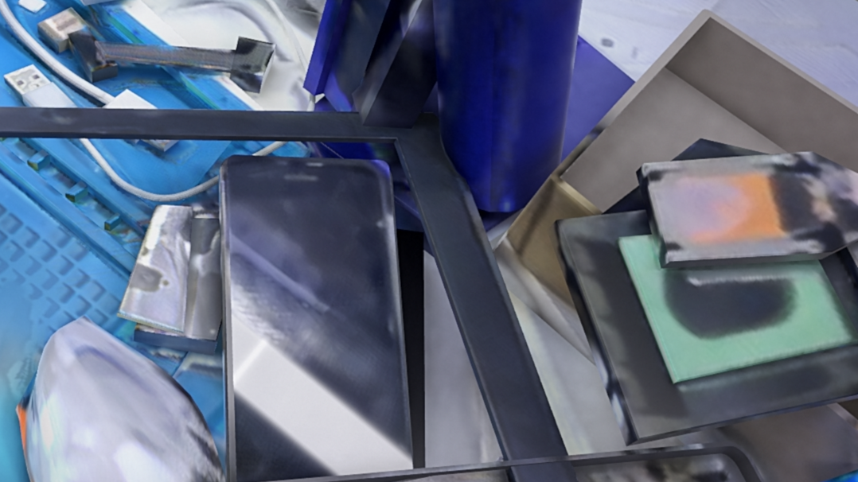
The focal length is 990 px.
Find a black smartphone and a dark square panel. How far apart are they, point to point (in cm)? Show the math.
Black smartphone: pixel (311, 389), depth ≈ 34.2 cm
Dark square panel: pixel (753, 305), depth ≈ 32.5 cm
Offset in the image plane ≈ 14.9 cm
Depth offset = 34.2 − 32.5 = 1.7 cm
Distance = √(offset in the image plane² + depth offset²) = √(14.9² + 1.7²) = 15.0 cm
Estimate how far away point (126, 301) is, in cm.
35.0
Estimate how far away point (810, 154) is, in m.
0.34
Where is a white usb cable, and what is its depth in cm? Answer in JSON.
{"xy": [126, 102], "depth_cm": 39.4}
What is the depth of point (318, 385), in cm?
34.3
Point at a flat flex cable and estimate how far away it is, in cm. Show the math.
Pixel: (247, 55)
Opposite edges: (43, 38), (266, 76)
Apparent size = √((266 − 43)² + (76 − 38)²) = 226 px
Physical size ≈ 9.2 cm
Depth = focal length × physical size ÷ apparent size = 990 × 9.2 ÷ 226 = 40.3 cm
